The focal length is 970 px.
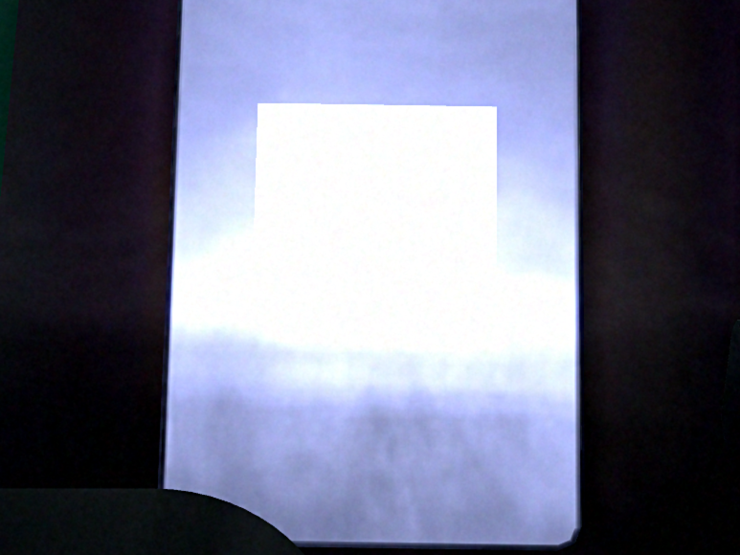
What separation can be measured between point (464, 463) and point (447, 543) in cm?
1.4

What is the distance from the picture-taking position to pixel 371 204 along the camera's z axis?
177 millimetres

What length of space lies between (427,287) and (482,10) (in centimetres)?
5.3

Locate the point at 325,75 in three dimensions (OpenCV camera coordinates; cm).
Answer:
(-0.8, -3.7, 17.9)

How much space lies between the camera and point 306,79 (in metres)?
0.179

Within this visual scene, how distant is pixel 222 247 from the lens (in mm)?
177

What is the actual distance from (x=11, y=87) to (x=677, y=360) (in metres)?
0.132

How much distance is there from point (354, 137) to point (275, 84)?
0.70 inches

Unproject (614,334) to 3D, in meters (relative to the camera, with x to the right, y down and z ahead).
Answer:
(0.044, 0.010, 0.174)

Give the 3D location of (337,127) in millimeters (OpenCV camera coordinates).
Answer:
(-6, -28, 178)

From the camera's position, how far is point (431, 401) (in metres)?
0.174

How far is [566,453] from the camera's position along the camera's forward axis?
0.172 meters

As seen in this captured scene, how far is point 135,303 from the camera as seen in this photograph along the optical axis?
0.582ft

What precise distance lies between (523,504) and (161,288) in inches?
2.97

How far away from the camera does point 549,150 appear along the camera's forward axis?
17.7 cm

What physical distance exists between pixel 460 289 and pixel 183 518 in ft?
0.475

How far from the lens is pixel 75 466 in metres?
0.175

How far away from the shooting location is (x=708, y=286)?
0.573 feet
